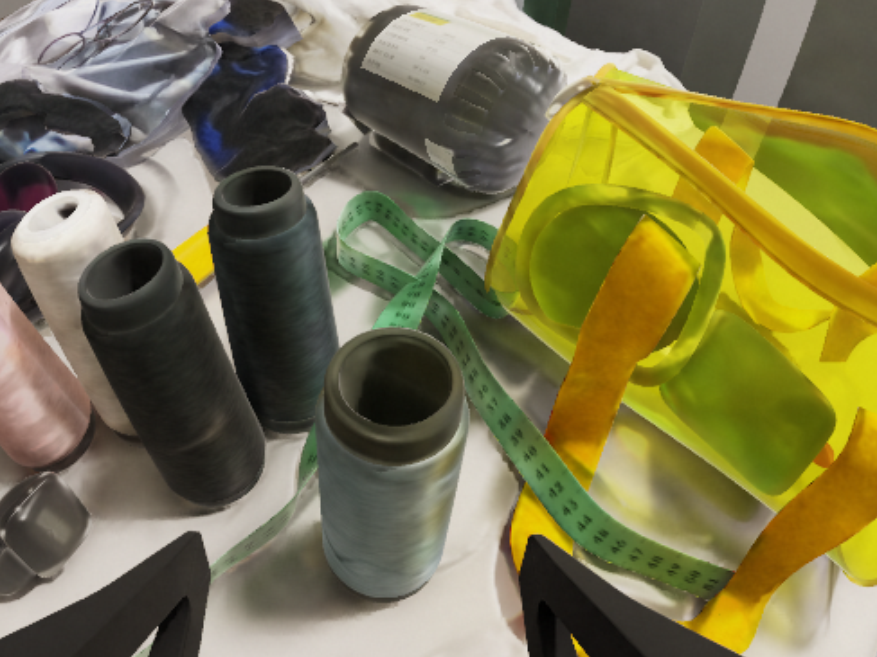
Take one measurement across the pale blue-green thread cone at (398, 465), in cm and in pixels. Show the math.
Actual size ≈ 3.6 cm
Endpoints: (317, 465), (461, 465)
Apparent size = 461 - 317 = 144 px
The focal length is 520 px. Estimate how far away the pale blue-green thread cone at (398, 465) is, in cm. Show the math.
Depth = focal length · actual size / apparent size = 520 · 3.6 / 144 = 13.0 cm
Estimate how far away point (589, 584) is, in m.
0.079
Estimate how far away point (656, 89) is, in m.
0.164
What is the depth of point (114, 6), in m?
0.366
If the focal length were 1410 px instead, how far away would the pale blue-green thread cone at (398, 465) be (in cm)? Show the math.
Depth = focal length · actual size / apparent size = 1410 · 3.6 / 144 = 35.2 cm
